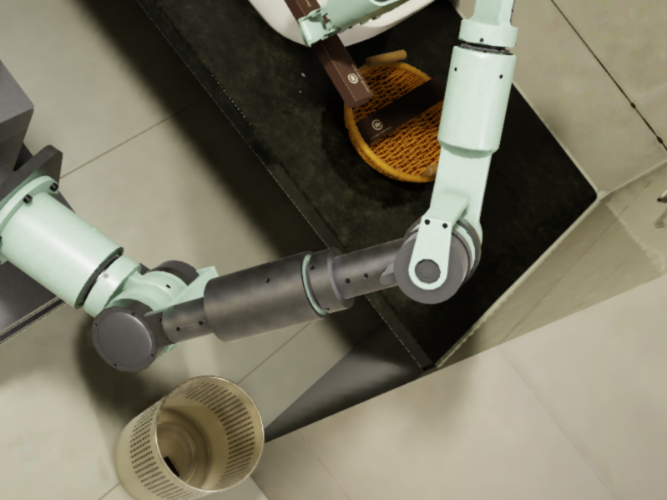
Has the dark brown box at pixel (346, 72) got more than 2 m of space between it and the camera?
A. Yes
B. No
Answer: B.
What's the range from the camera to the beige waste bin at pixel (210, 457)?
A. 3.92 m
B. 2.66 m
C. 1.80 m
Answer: C.
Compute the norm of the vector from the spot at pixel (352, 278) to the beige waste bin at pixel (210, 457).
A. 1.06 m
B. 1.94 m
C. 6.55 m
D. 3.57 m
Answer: A.
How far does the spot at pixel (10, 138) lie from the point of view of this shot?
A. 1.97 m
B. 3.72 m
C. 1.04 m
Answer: C.
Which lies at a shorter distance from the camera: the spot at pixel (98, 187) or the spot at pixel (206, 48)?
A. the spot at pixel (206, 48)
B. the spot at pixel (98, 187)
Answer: A.
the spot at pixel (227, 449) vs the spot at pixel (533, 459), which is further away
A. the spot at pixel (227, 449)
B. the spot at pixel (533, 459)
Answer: A.
